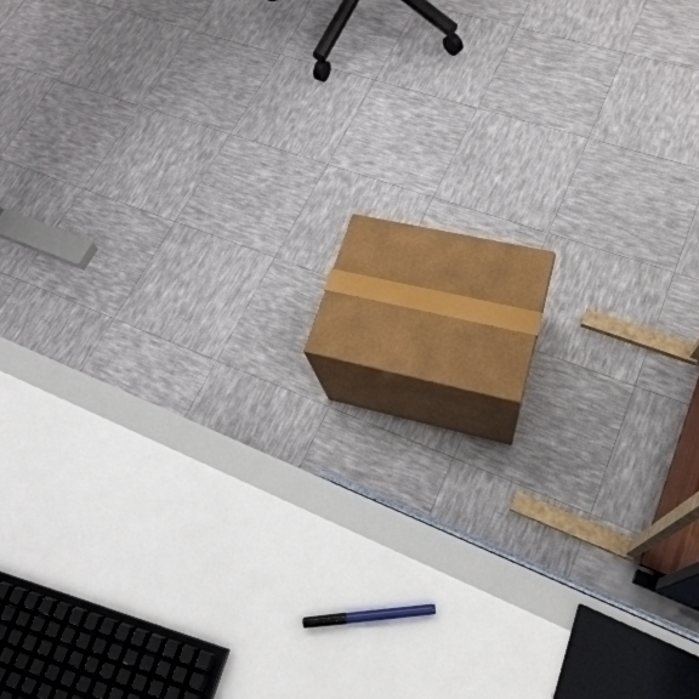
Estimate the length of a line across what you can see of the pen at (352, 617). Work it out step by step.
Real size ≈ 13.9 cm
Edges: (302, 622), (435, 609)
Apparent size = √((435 − 302)² + (622 − 609)²) = 134 px
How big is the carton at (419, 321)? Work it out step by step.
Real size ≈ 41.9 cm
Edges: (321, 299), (535, 349)
Apparent size = √((535 − 321)² + (349 − 299)²) = 220 px
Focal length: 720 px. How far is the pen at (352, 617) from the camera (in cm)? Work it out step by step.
Distance from the camera = focal length × real size / apparent size = 720 × 13.9 / 134 = 74.7 cm
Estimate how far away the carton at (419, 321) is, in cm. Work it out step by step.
Distance from the camera = focal length × real size / apparent size = 720 × 41.9 / 220 = 137.1 cm
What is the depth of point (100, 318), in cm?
178.7
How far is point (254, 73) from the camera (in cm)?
204.9
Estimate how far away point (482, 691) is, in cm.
72.2
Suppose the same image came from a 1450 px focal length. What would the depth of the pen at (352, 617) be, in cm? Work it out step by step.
Distance from the camera = focal length × real size / apparent size = 1450 × 13.9 / 134 = 150.4 cm
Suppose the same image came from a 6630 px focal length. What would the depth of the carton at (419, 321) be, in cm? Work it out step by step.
Distance from the camera = focal length × real size / apparent size = 6630 × 41.9 / 220 = 1262.7 cm
